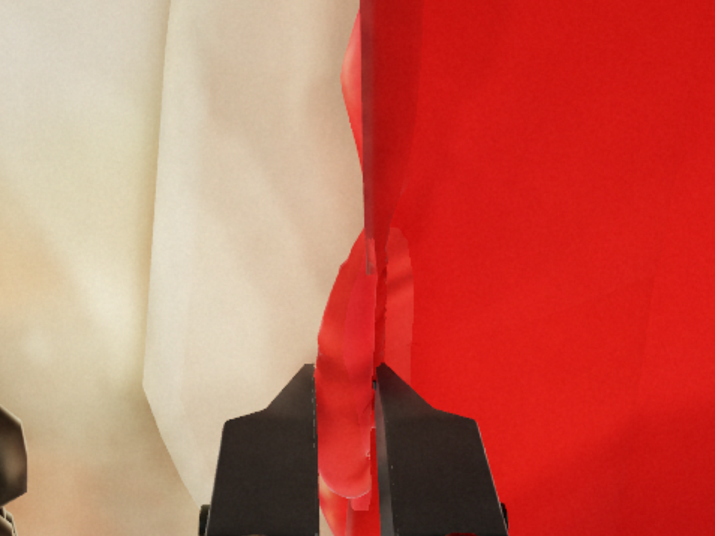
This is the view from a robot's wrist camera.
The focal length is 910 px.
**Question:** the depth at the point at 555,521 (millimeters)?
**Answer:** About 199 millimeters.

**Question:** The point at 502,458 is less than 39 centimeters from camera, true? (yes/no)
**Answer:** yes

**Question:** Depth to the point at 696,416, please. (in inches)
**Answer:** It's 8 inches away.

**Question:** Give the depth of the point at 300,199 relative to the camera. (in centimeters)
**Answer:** Close to 17 centimeters.

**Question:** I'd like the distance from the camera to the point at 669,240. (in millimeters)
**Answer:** Its depth is about 179 millimeters.

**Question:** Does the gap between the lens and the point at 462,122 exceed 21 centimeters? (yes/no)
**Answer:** no

